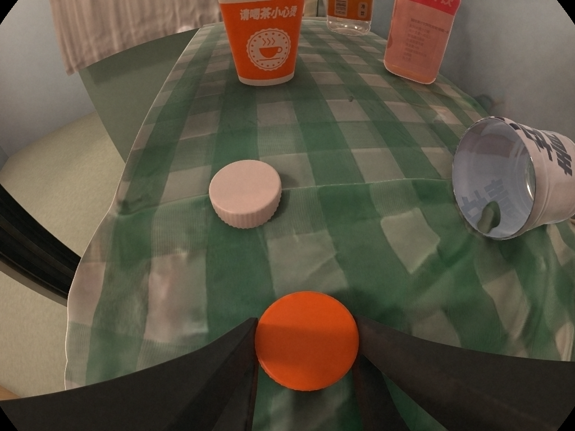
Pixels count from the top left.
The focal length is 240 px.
Report the point-to-point distance between the plastic cup at pixel 513,176 and the pink drink bottle at pixel 427,24. Measure in inches. Digits only. Answer: 7.4
From where the camera is, is the plastic cup at pixel 513,176 the more distant one compared to the pink drink bottle at pixel 427,24? Write 1 for yes and 0 for no. Answer: 0
hey which is further back, the surface at 246,46 or the surface at 310,204 Answer: surface at 246,46
dist the surface at 112,253 to the surface at 513,248? Measure in inches. Digits only. Answer: 9.9
Is the surface at 112,253 in front of the surface at 266,89, as seen from the camera? Write 1 for yes and 0 for no. Answer: 1
Camera distance of the surface at 154,222? Measure in inches. Digits only. Answer: 4.6
Estimate depth: the surface at 260,173. Measure in inches. Digits only. Answer: 4.7
What is the distance between the camera and the surface at 513,248? Measure in inches. Digits only. Answer: 4.2
